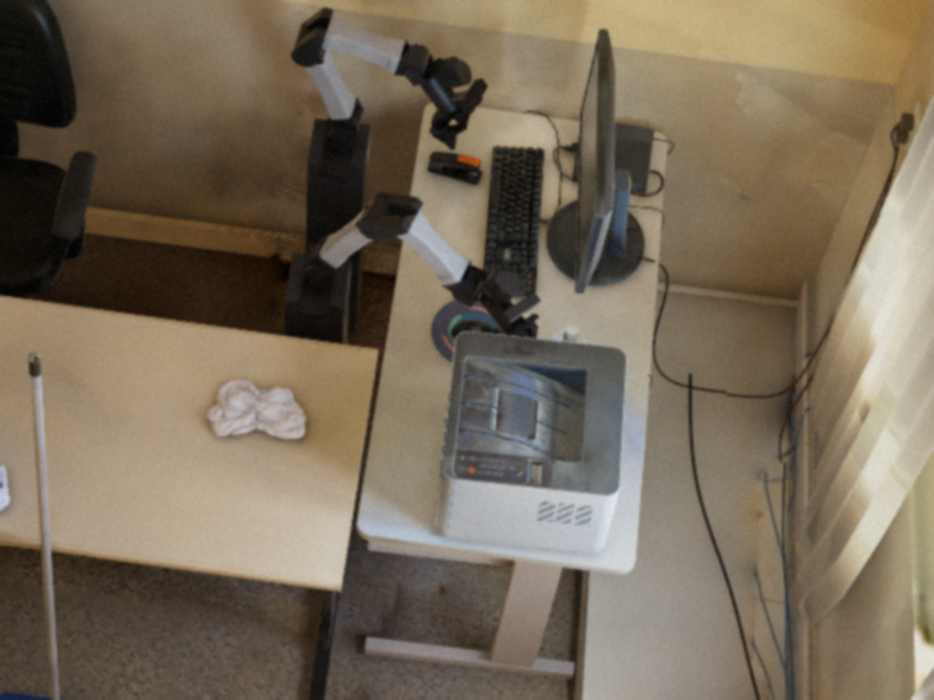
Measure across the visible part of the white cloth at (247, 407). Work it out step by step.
Real size ~ 19.8 cm
Edge pixels: (212, 406), (301, 410)
Size in pixels = sqrt((301 - 212)**2 + (410 - 406)**2) = 89 px
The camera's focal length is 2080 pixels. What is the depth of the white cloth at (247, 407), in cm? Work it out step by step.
Distance from the camera = focal length * real size / size in pixels = 2080 * 19.8 / 89 = 462.7 cm
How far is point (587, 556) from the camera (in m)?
4.564
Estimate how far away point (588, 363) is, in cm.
451.8
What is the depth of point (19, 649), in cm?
512.1
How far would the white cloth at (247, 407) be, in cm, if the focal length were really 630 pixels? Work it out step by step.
Distance from the camera = focal length * real size / size in pixels = 630 * 19.8 / 89 = 140.2 cm
